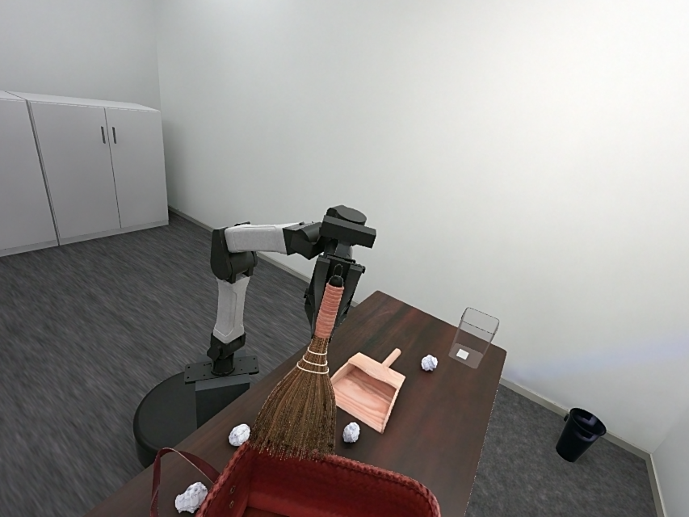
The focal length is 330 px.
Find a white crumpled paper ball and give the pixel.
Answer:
(187, 500)

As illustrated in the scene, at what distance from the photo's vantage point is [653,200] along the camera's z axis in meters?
1.459

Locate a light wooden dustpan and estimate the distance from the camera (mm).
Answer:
[367,402], 949 mm

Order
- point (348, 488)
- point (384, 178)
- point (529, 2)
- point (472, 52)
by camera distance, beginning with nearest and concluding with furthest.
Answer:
1. point (348, 488)
2. point (529, 2)
3. point (472, 52)
4. point (384, 178)

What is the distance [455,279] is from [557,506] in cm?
122.6

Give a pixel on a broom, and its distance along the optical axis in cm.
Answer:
[300, 422], 54.4 cm

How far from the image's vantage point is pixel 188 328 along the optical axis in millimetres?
2189

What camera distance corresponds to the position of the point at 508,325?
2.008 metres

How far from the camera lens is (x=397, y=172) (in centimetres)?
216.6

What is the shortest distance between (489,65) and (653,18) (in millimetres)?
650

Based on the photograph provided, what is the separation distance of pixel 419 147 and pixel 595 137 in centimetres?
90.2

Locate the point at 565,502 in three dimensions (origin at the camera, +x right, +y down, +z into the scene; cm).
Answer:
(102.9, 113.3, 149.0)

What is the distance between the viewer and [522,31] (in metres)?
1.583

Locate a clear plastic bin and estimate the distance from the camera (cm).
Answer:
(475, 340), 111.0 cm

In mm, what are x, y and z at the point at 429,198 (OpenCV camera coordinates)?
(546, -384, 2088)

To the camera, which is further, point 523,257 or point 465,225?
point 465,225

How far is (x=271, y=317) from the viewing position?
7.907 feet

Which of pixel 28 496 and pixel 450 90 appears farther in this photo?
pixel 450 90

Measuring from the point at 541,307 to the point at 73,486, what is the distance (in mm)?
2312

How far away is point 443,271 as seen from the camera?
7.107 feet

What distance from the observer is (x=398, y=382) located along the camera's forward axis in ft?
3.139
